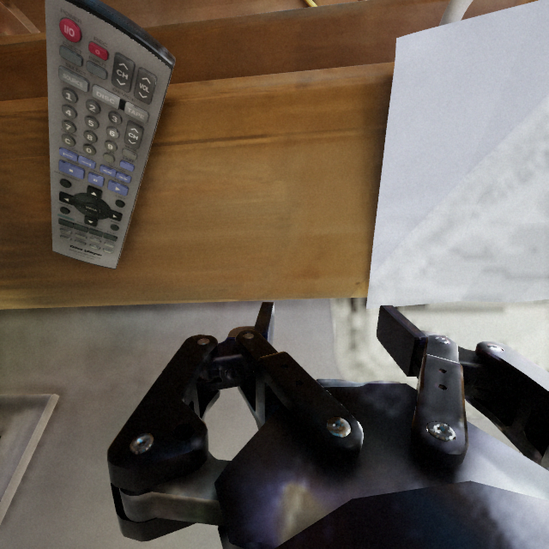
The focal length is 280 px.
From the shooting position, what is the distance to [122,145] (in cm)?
15.9

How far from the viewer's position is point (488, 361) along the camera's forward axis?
0.11 m

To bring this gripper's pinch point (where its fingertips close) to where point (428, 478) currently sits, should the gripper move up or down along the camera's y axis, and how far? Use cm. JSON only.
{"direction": "down", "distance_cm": 2.3}

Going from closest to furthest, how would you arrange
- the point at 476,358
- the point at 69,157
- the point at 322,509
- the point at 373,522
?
1. the point at 373,522
2. the point at 322,509
3. the point at 476,358
4. the point at 69,157

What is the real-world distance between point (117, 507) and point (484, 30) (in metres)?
0.22

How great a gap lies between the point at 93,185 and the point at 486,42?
226 mm

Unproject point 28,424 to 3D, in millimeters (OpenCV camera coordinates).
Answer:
(-269, 164, 302)

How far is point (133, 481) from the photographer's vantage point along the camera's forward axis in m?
0.07

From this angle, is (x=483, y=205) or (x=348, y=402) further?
(x=483, y=205)

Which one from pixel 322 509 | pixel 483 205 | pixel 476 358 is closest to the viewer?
pixel 322 509

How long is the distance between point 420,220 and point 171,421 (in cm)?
22.0

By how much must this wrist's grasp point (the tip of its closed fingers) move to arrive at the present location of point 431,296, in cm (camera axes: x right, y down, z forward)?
(15.1, 0.2, 15.0)

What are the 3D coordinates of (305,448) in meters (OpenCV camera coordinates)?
(0.008, 0.044, 0.070)

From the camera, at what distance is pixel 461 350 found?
120 millimetres

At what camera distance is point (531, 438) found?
9.4cm

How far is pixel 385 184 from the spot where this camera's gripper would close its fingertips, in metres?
0.10

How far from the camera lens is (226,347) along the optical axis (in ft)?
0.39

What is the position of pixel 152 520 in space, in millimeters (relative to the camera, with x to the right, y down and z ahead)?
(-31, 62, 70)

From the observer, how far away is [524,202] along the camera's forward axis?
0.644ft

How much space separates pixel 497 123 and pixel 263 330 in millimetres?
170

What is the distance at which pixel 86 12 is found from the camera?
113mm

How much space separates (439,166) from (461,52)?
0.208ft

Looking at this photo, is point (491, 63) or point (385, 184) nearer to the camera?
point (491, 63)

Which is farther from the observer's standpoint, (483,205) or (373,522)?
(483,205)

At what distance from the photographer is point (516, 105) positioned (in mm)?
144

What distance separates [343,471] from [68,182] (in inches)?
8.50

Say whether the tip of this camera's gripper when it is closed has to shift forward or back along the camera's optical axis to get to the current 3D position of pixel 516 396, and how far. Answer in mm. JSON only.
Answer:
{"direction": "back", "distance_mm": 66}
